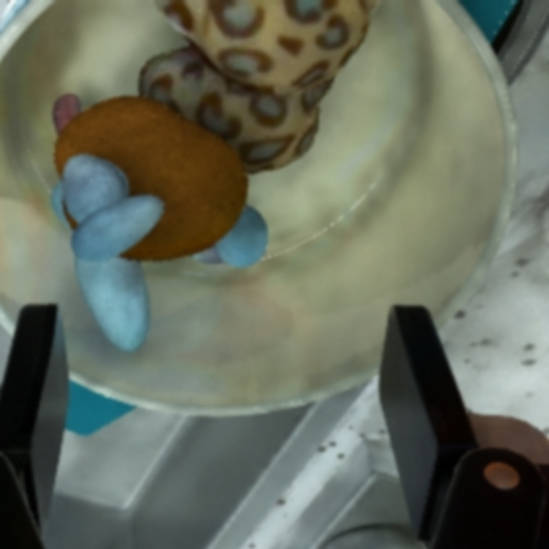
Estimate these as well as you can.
Q: how far are the fingertips from the point at (546, 361)? Report lengths in cm. Digits only.
20.9
How far forward is the point at (172, 496), measured from the fingertips along where the gripper points? Report lengths in cm. Digits only.
15.7
quick check: the point at (264, 150) left or right of the tool tip
right
Is the point at (172, 496) located at the right of the gripper, in this picture? Reply YES or NO.
NO.
